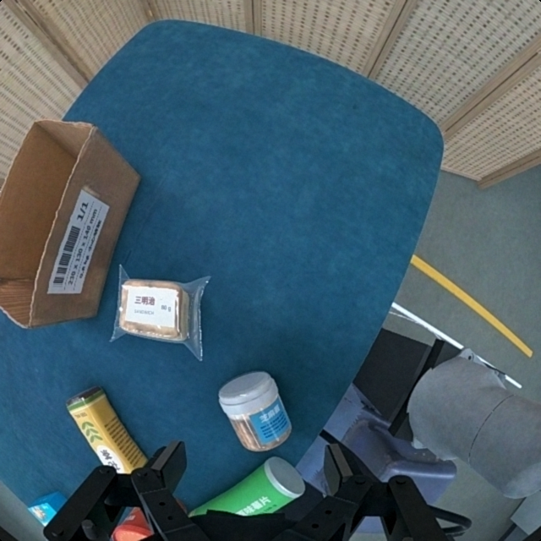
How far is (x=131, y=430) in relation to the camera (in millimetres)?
333

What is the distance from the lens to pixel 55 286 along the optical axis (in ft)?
0.77

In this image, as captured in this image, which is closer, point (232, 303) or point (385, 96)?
point (232, 303)

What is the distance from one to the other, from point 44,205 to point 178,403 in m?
0.37

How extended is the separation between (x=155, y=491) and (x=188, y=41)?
25.04 inches

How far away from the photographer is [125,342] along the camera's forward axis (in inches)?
13.40

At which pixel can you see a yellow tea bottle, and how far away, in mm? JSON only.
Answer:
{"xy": [105, 421], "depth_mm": 293}

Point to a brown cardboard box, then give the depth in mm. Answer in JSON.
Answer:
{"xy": [73, 193], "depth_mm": 219}

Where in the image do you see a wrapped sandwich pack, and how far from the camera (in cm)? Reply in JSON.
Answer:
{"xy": [179, 309], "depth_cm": 28.9}

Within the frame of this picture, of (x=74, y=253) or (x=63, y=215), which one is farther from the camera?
(x=74, y=253)

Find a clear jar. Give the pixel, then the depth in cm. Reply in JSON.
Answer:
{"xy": [274, 423], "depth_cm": 27.6}

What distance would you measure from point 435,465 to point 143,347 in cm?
55.6

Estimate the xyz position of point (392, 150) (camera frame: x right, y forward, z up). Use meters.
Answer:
(0.199, 0.366, 0.195)

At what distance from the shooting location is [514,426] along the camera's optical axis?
0.495 feet

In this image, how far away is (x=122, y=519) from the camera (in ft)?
1.04

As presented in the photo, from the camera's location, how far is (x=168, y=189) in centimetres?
35.3

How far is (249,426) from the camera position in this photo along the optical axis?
0.27m

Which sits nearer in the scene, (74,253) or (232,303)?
(74,253)

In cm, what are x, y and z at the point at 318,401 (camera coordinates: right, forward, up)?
(6.9, 34.4, -19.0)

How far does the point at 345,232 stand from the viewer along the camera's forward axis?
14.03 inches

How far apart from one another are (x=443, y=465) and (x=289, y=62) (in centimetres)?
81.0
